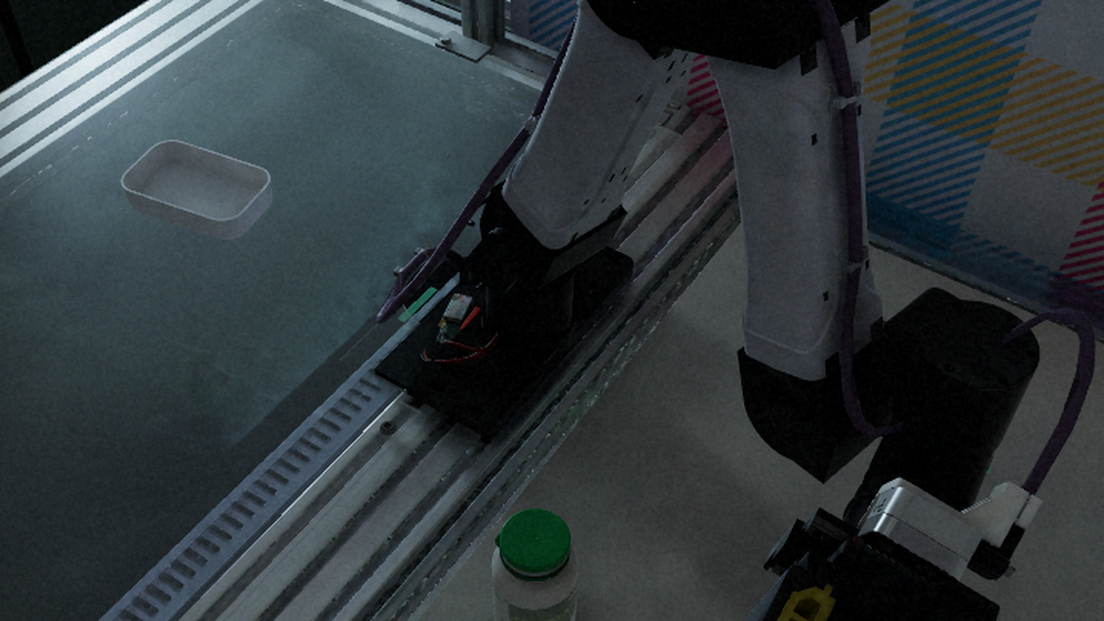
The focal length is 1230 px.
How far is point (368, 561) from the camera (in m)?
0.795
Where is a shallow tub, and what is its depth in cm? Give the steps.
Pixel: (208, 205)
Edges: (131, 166), (264, 210)
Apparent span = √((264 − 131)² + (210 − 166)²) = 140 px
Physical span ≈ 11.6 cm
Distance from the camera = focal length × physical span ÷ apparent span = 1230 × 11.6 ÷ 140 = 101.9 cm
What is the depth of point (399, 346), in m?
0.902
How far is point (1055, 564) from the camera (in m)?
0.807
